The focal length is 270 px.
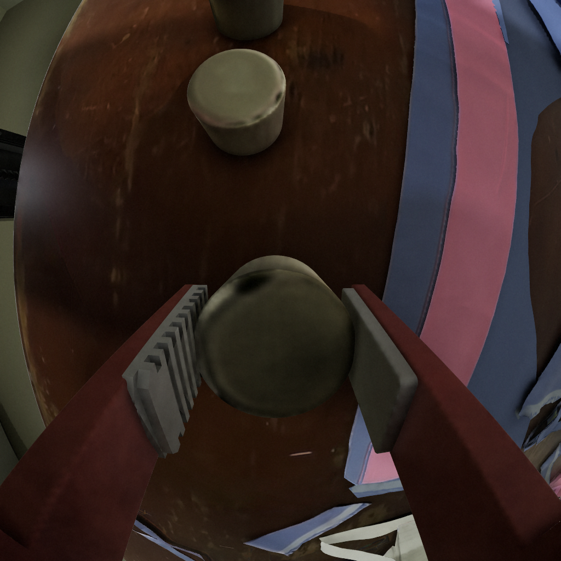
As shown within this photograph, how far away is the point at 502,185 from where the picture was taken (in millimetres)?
123

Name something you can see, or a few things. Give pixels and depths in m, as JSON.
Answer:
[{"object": "pink strip", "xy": [468, 326], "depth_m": 0.138}, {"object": "blue fabric", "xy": [432, 78], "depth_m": 0.111}, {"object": "white folded paper strip", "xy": [380, 530], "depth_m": 0.176}, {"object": "small cylinder", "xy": [284, 354], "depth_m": 0.059}, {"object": "cream thread spool", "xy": [248, 124], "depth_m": 0.083}, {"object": "blue offcut", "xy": [290, 542], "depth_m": 0.173}]

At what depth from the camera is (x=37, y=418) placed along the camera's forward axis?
1063 millimetres

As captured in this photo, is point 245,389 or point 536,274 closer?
point 245,389

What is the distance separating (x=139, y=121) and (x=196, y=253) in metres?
0.080

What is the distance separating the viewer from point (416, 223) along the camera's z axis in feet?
0.418

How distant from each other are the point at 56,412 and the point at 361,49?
12.76 inches

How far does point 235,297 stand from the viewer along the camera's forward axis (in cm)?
5.7

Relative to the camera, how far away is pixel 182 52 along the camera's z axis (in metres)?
0.108

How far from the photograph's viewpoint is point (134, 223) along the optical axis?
125mm

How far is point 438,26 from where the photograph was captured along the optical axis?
103 millimetres

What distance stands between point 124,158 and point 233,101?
3.00 inches

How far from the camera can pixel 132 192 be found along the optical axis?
0.401 feet

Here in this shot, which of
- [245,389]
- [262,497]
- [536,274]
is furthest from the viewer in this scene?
[262,497]

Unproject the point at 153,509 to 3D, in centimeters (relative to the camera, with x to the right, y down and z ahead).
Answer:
(-11.5, 20.7, 16.7)

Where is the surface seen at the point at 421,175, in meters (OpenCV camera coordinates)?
(0.074, -0.055, 0.123)

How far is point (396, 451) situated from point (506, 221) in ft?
0.537

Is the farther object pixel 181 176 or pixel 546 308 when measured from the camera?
pixel 546 308
